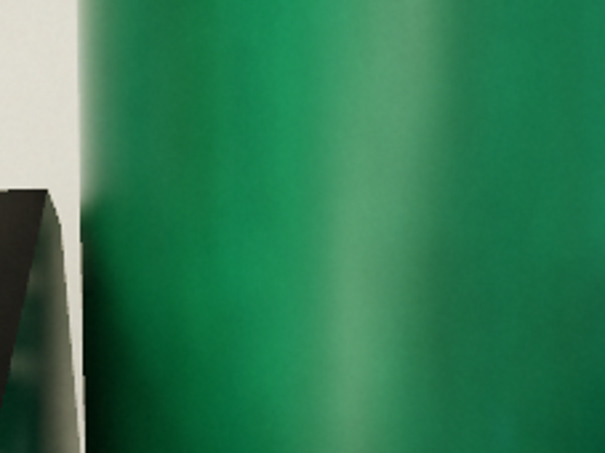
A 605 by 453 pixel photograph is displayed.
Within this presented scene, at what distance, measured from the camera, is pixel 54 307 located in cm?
7.5

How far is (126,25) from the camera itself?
68 millimetres

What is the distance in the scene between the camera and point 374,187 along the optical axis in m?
0.063

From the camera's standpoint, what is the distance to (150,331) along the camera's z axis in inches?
2.68

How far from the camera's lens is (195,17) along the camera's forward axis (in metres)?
0.065

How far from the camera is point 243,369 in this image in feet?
0.214

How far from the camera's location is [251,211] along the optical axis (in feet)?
0.212
